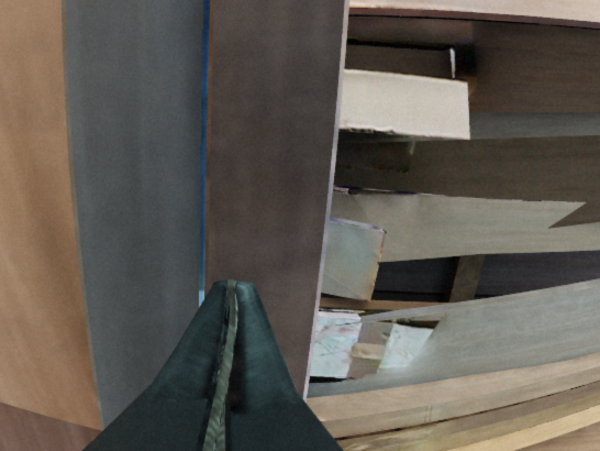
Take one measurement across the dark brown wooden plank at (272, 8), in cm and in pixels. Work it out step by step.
True size ≈ 2.9 cm
Edges: (210, 6), (348, 12)
Apparent size = √((348 − 210)² + (12 − 6)²) = 138 px
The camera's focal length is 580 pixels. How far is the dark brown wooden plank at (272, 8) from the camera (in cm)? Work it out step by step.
Depth = focal length × true size / apparent size = 580 × 2.9 / 138 = 12.2 cm
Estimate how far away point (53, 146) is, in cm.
21.6
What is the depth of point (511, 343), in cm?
100.6
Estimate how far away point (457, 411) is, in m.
0.92
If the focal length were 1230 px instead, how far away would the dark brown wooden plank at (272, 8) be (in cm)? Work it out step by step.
Depth = focal length × true size / apparent size = 1230 × 2.9 / 138 = 25.8 cm
